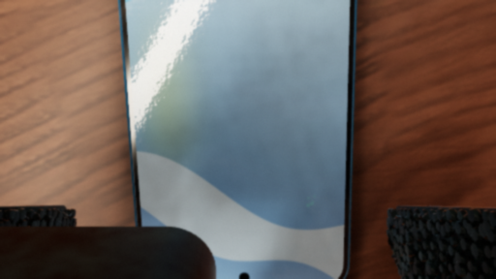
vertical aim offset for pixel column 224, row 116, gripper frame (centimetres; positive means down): -2.7
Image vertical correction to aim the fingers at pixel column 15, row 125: up
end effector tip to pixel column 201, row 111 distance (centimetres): 4.1
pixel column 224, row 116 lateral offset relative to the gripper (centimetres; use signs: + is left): 0.3
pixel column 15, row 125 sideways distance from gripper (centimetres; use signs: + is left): 7.7
